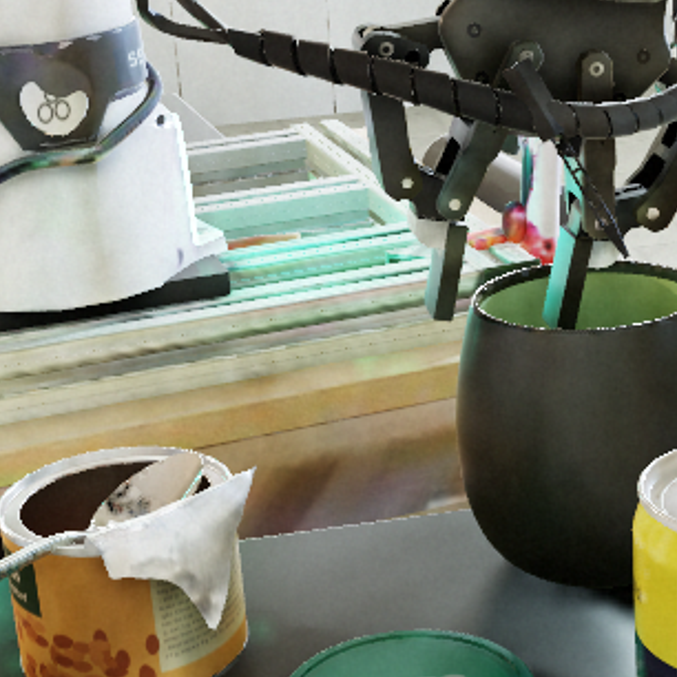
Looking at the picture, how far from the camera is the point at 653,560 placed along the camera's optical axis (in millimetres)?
373

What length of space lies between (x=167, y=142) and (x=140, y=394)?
0.141m

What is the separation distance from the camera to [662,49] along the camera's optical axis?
1.918 ft

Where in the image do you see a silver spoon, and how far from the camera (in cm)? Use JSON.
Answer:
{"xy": [142, 492], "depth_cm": 62.5}

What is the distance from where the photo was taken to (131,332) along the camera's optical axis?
892mm

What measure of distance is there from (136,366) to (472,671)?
0.380m

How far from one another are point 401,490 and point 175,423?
0.140 meters

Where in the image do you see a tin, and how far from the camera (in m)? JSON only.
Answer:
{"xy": [107, 647], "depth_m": 0.580}

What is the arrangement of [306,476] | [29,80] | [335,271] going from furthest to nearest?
[335,271] → [306,476] → [29,80]

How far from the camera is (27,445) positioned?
2.815ft

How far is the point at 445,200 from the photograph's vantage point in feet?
1.935

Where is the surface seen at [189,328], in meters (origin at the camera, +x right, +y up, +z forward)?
(-0.080, 0.005, 0.901)

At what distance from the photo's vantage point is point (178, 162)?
37.00 inches

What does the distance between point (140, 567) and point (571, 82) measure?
22.3 cm

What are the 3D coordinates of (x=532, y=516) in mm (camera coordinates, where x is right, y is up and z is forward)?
(70, -65, 610)

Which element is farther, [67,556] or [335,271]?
[335,271]

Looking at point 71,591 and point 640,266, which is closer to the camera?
point 71,591

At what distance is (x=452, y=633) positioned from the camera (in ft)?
1.978

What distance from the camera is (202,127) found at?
1690 millimetres
